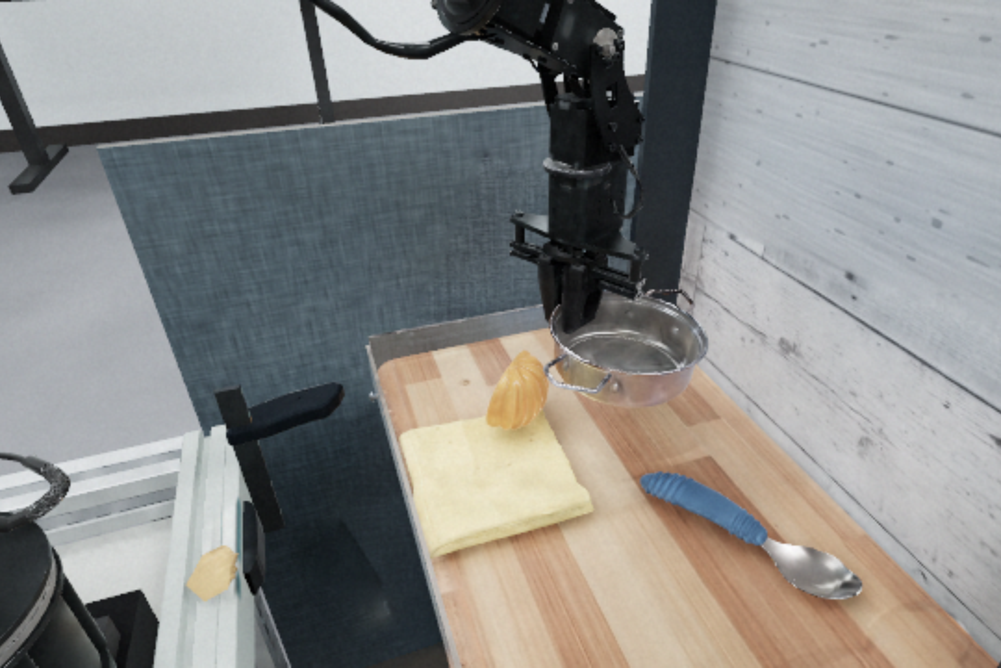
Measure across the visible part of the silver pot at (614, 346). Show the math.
Physical size ≈ 9.2 cm
Edges: (554, 348), (708, 348)
Size in pixels = 708 - 554 = 154 px
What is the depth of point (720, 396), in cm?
48.2
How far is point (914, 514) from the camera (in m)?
0.335
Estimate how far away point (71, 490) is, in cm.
42.2
